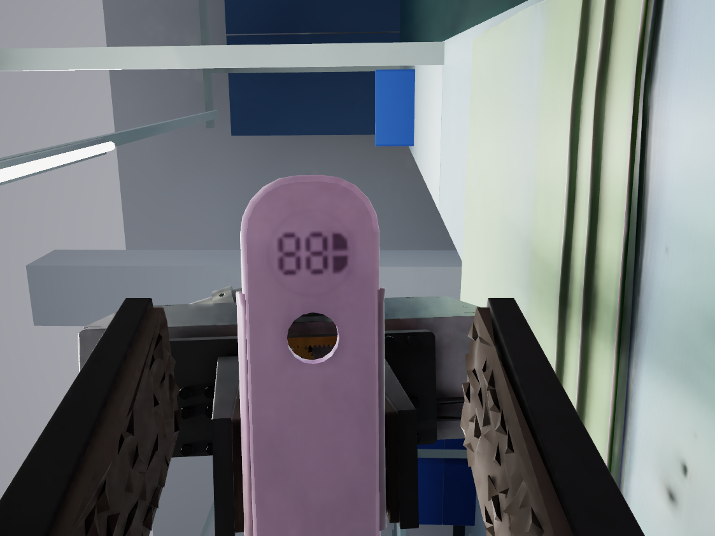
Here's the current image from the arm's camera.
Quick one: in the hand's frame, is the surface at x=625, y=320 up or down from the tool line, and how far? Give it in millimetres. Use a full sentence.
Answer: The TCP, moving up or down in the end effector's frame to center on the surface at x=625, y=320, needs to go 117 mm down.
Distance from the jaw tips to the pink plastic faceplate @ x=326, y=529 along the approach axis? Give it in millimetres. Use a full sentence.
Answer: The approach depth from the fingertips to the pink plastic faceplate @ x=326, y=529 is about 9 mm.
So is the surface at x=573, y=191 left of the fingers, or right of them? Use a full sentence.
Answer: Horizontally, the surface at x=573, y=191 is offset from the gripper to the right.
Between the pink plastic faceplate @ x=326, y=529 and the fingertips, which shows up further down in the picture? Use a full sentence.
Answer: The pink plastic faceplate @ x=326, y=529 is further down in the picture.
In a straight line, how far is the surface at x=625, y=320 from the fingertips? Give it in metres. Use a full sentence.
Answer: The surface at x=625, y=320 lies roughly 0.267 m from the fingertips.
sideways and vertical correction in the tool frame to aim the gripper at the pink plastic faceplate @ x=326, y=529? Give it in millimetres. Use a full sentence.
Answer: The alignment correction needed for the pink plastic faceplate @ x=326, y=529 in the tool frame is 1 mm right and 49 mm down.
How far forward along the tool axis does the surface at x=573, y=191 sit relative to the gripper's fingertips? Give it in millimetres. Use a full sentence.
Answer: The forward offset of the surface at x=573, y=191 from the gripper's fingertips along the gripper's pointing direction is 272 mm.
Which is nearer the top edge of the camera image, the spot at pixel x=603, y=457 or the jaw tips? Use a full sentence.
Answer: The jaw tips are nearer the top of the camera image than the spot at pixel x=603, y=457.
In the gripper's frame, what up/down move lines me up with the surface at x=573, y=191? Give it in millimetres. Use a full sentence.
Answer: The TCP, moving up or down in the tool frame to center on the surface at x=573, y=191, needs to go 83 mm down.
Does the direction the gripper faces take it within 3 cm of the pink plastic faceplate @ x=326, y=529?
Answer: No.
